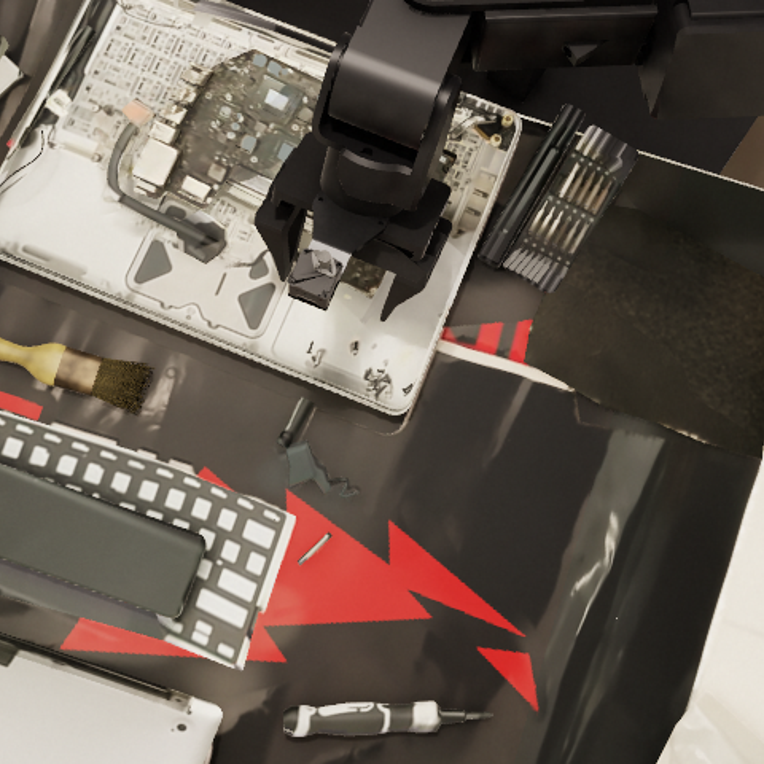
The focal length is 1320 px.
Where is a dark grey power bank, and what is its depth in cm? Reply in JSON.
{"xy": [102, 549], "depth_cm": 88.3}
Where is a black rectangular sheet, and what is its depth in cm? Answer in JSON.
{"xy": [691, 346], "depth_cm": 93.1}
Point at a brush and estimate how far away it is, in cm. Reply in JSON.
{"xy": [48, 360], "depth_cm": 91.4}
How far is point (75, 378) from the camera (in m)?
0.911
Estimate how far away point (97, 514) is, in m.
0.888
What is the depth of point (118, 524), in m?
0.887
